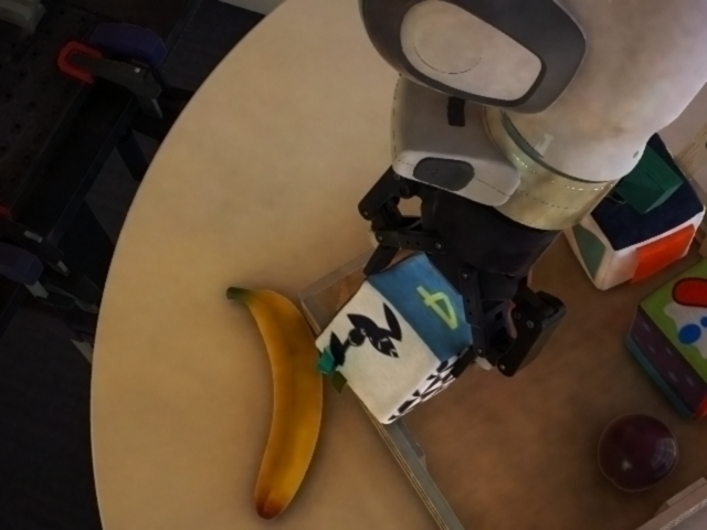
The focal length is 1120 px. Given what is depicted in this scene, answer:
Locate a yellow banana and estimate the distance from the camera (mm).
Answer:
(299, 437), 810 mm

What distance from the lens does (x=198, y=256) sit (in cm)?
91.4

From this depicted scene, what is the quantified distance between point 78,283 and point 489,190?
1.733 ft

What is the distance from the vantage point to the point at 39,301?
1.030 meters

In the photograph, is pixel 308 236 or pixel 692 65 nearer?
pixel 692 65

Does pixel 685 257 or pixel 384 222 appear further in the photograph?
pixel 685 257

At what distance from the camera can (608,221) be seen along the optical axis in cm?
80.3

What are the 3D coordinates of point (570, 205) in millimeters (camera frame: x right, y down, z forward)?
(117, -32, 606)

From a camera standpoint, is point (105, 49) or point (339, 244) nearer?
point (339, 244)

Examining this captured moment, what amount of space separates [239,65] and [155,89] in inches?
3.80

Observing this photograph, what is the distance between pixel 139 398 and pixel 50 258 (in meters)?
0.177

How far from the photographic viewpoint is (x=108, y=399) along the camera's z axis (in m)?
0.872

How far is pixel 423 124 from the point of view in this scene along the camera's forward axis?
0.602 m

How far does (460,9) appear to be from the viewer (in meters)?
0.513

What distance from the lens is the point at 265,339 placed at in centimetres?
85.0

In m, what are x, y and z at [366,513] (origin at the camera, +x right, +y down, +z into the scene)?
(0.009, 0.182, 0.820)

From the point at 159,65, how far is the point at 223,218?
0.216 m

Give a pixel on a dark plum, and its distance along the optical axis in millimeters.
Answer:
[649,451], 768 millimeters

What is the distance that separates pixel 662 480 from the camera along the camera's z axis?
78.3 cm
